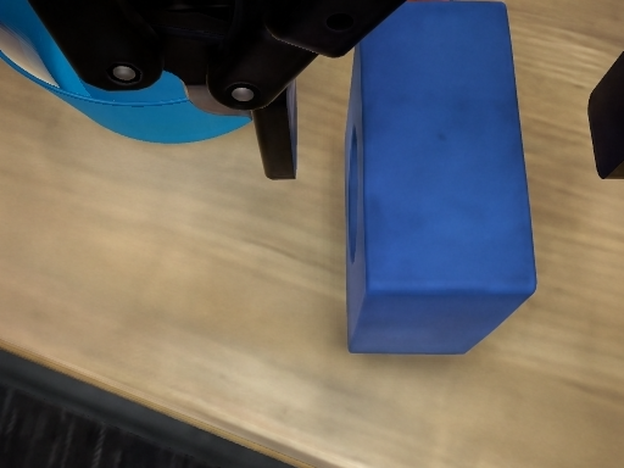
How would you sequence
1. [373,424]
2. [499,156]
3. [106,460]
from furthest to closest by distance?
1. [106,460]
2. [373,424]
3. [499,156]

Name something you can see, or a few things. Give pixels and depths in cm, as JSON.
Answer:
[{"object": "blue block", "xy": [452, 115], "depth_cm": 15.7}]

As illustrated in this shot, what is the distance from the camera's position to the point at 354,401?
8.32 inches

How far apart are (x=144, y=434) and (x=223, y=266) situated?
3.339 feet

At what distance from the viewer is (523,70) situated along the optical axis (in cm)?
25.1

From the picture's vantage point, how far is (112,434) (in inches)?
45.42

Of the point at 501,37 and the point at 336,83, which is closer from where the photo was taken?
the point at 501,37

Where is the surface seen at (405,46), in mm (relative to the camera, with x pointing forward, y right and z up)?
(164, 22, 45)

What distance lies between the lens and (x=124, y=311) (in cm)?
22.1

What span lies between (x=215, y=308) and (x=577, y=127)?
5.57 inches

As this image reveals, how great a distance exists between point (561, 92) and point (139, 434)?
105.8 cm

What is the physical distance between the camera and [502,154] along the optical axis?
0.504 feet

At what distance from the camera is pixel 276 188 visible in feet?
0.77

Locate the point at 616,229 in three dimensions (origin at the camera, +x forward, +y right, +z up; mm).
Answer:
(230, 102, 1)

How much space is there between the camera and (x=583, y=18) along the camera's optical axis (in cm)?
25.9

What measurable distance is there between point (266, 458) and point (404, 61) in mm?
1071

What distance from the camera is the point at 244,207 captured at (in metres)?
0.23

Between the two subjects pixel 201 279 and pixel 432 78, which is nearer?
pixel 432 78
